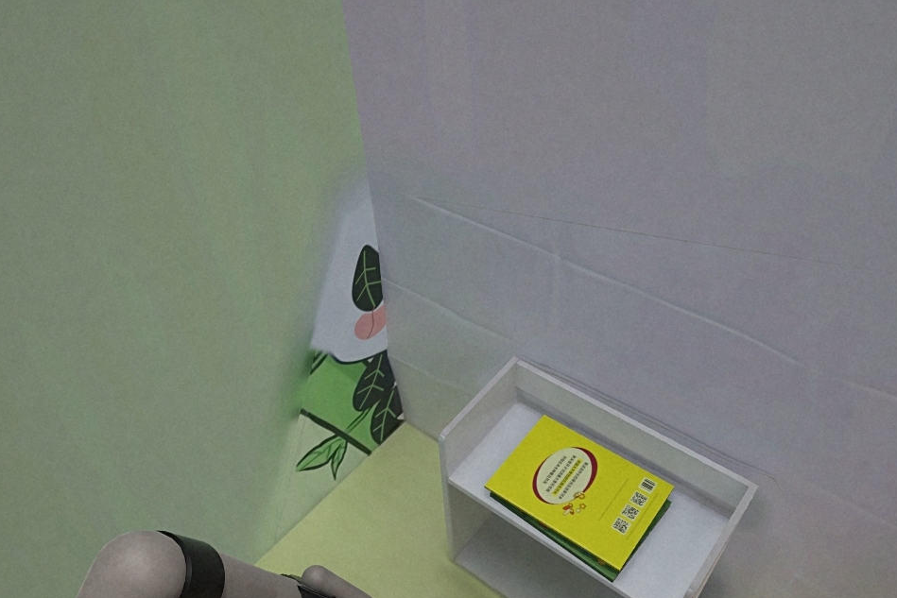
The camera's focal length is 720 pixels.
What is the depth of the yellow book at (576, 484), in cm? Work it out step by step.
Physical size ≈ 22.2 cm
Edge pixels: (516, 447), (646, 529)
Size in pixels = √((646 - 516)² + (529 - 447)²) = 154 px
Distance from the camera = focal length × physical size / size in pixels = 720 × 22.2 / 154 = 103.8 cm
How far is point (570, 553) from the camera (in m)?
1.01
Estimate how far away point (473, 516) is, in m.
1.28
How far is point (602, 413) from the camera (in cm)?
104.8
